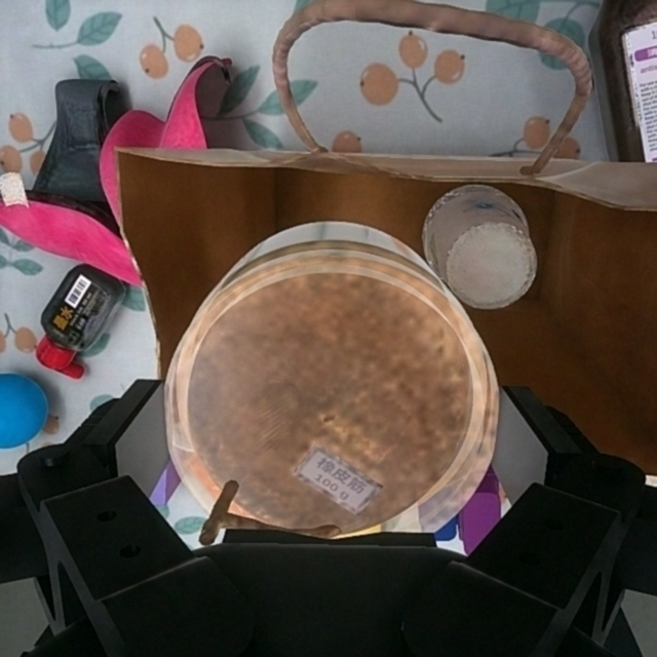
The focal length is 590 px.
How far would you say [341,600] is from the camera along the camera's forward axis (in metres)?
0.073

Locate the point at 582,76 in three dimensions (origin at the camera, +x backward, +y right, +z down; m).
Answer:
(-0.119, 0.052, -0.051)

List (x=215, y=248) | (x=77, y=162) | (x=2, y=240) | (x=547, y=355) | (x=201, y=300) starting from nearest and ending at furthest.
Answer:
(x=201, y=300) → (x=215, y=248) → (x=547, y=355) → (x=77, y=162) → (x=2, y=240)

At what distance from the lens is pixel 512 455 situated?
131 mm

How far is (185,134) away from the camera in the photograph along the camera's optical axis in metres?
0.341

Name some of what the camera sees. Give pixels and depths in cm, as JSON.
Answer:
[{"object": "black bottle", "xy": [75, 310], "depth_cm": 47.0}, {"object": "cup", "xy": [475, 221], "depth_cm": 34.2}]

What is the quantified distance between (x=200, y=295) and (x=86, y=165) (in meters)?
0.207

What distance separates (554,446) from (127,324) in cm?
44.5

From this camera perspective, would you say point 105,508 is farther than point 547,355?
No

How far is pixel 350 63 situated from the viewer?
16.21 inches

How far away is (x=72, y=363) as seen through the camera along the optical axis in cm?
50.7

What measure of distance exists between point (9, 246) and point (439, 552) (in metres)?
0.505

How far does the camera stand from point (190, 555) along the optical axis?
0.233ft

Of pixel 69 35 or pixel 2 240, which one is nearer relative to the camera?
pixel 69 35

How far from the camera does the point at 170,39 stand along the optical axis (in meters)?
0.421

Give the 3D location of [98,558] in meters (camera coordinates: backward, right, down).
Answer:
(-0.070, -0.028, 0.028)

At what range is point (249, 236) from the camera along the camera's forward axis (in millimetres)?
364

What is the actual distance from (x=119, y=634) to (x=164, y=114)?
17.27 inches
